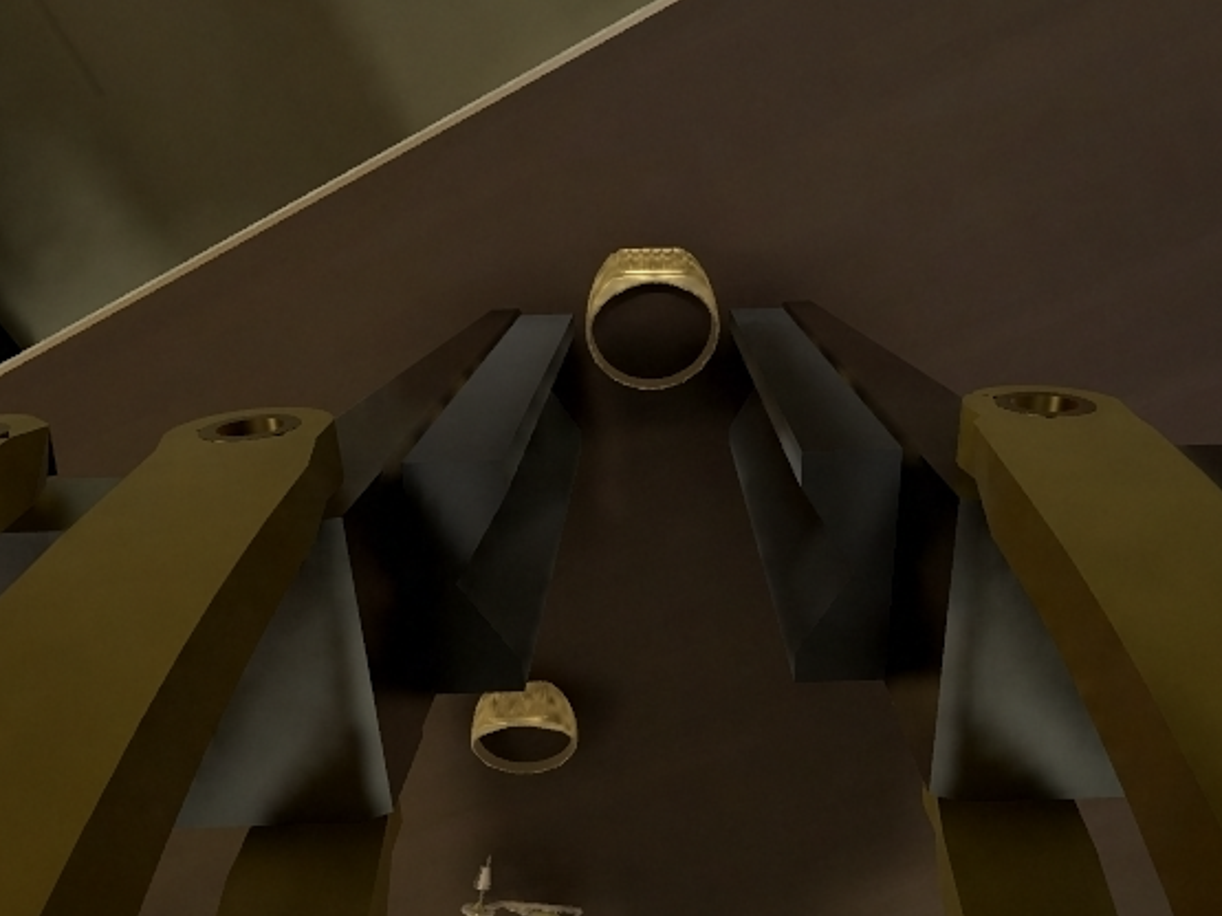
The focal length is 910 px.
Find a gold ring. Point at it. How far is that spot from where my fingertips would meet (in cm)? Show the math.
Where the fingertips would meet: pixel (653, 382), depth ≈ 13.2 cm
Gold ring: pixel (628, 260), depth ≈ 12.5 cm
Forward = object depth - fingertip depth = 12.5 - 13.2 = -0.7 cm
Right of the fingertips ≈ -0.3 cm
Down from the fingertips ≈ -1.6 cm
Distance = √(forward² + right² + down²) = √((-0.7)² + (-0.3)² + (-1.6)²) = 1.8 cm
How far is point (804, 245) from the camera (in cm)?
13.0
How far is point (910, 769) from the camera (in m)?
0.182
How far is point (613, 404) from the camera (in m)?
0.139
